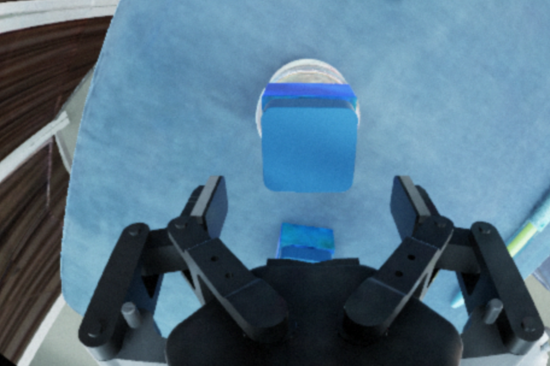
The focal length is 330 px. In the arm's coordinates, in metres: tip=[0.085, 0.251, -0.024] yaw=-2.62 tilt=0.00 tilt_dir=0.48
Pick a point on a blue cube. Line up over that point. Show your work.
Blue cube: pixel (293, 113)
Where the gripper would land: (308, 155)
Error right in the image ≈ -0.009 m
Error up in the image ≈ 0.026 m
Image right, in the arm's axes = (cos(yaw), sin(yaw)) = (cos(-2.62), sin(-2.62)) = (-0.867, -0.498)
Image up, in the arm's axes = (-sin(yaw), cos(yaw)) = (0.498, -0.867)
Move = error right · image right + error up · image up = -0.009 · (-0.867, -0.498) + 0.026 · (0.498, -0.867) = (0.021, -0.018) m
Target = tip + move = (0.085, 0.251) + (0.021, -0.018) = (0.106, 0.233) m
Distance to move = √(0.021² + (-0.018)²) = 0.028 m
Lined up before the move (within 0.02 m)? 0.028 ≥ 0.02, so no
